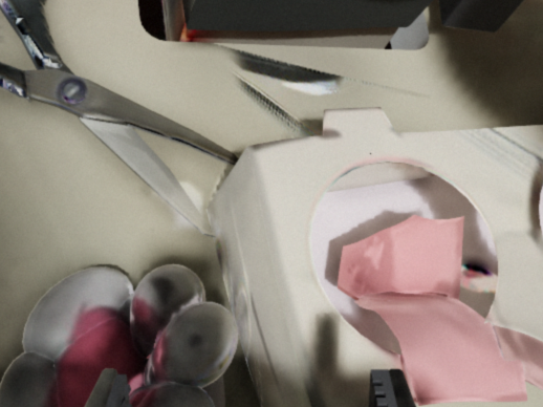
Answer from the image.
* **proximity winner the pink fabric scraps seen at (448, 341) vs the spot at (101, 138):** The pink fabric scraps seen at (448, 341).
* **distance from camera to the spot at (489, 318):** 9.9 inches.
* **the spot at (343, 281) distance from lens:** 11.0 inches.
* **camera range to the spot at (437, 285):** 10.8 inches.
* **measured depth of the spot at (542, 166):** 11.2 inches.
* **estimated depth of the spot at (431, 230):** 11.0 inches.
